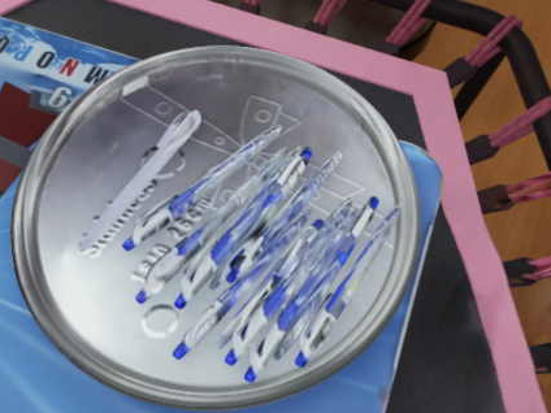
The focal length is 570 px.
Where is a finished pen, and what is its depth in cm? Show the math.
Position in the image: (278, 246)
Edges: (175, 357), (310, 207)
Span in pixels = sqrt((310 - 175)^2 + (357 - 207)^2) = 202 px
Real span: about 12.7 cm
Distance = focal length * real span / span in pixels = 570 * 12.7 / 202 = 35.8 cm
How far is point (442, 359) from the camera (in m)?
0.548
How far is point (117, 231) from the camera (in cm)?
36.9
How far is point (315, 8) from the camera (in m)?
0.860
